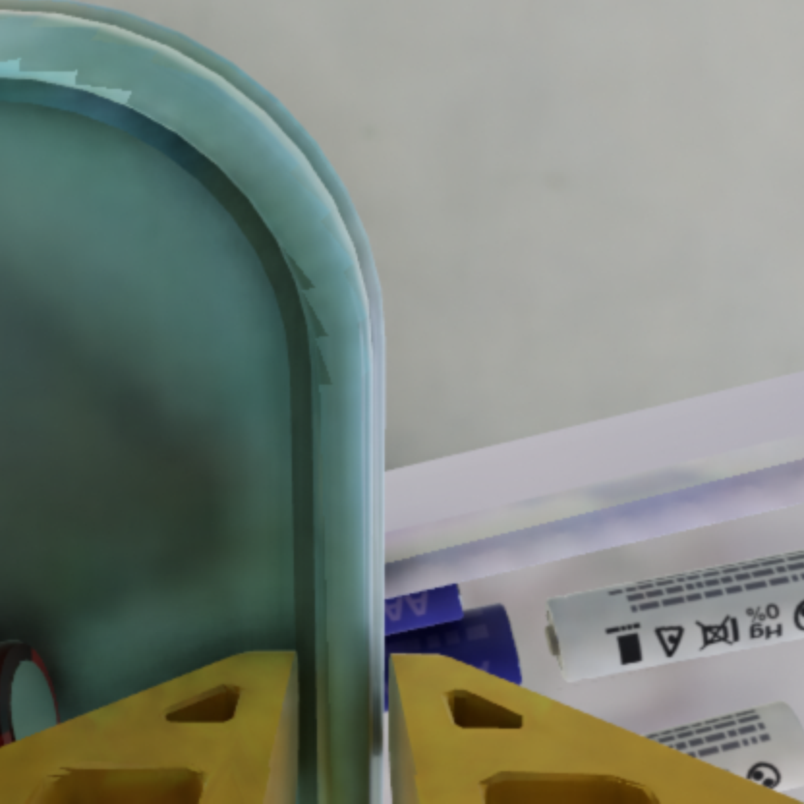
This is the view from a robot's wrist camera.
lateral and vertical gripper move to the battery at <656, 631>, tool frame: Right: 5 cm / down: 5 cm.
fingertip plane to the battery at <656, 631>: 6 cm.
